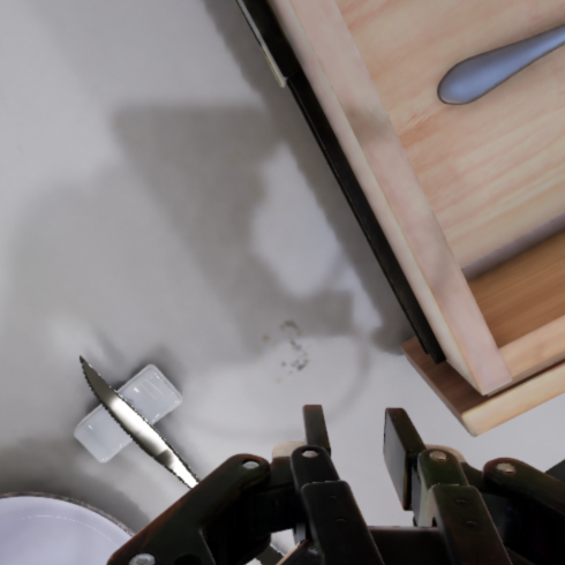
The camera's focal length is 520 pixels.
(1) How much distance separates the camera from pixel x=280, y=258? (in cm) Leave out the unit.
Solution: 33.3
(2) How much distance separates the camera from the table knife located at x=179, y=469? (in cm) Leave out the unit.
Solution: 33.9
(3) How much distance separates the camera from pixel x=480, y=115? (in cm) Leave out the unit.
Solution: 29.6
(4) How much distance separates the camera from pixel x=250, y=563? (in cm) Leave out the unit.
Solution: 36.8
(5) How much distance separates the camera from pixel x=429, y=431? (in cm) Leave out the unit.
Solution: 35.3
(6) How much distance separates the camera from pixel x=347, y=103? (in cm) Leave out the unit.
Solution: 20.7
